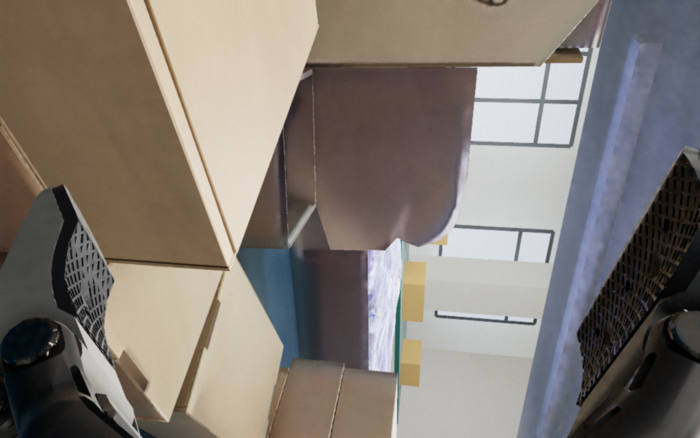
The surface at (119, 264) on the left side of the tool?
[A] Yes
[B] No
A
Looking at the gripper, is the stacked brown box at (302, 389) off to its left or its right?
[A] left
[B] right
A
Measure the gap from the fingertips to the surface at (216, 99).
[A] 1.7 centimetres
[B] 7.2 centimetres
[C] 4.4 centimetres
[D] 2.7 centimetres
B
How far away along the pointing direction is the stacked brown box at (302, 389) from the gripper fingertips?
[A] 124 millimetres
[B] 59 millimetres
A
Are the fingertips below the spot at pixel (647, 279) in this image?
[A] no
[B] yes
A
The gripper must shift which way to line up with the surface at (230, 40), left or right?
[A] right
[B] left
B
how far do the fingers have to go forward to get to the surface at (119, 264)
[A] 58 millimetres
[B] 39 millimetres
B
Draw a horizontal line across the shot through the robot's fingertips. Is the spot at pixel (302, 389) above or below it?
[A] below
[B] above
A
